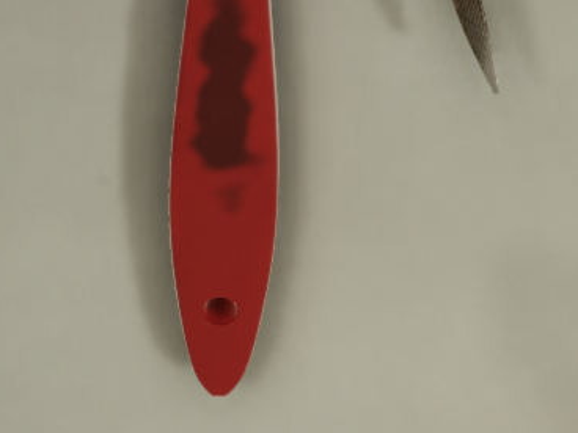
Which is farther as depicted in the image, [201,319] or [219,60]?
[201,319]

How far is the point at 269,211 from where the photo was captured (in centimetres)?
17.1

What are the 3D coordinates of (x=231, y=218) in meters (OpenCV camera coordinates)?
(-0.007, 0.000, 0.171)

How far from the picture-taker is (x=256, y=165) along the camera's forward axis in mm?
167

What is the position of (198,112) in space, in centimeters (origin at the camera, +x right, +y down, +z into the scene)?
(-1.0, -1.2, 16.3)

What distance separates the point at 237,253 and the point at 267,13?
0.03 meters

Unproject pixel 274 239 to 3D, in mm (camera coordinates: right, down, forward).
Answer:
(-2, 3, 174)

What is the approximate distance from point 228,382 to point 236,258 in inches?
0.78

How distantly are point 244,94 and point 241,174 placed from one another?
0.035 feet

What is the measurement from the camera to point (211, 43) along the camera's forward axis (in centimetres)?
15.8

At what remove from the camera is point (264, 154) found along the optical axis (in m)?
0.17

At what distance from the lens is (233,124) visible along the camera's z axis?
0.16m

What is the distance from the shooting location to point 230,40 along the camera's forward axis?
15.8 centimetres

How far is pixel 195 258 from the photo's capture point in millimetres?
175

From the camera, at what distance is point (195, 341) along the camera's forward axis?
7.18 inches

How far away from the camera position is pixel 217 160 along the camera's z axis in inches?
6.57
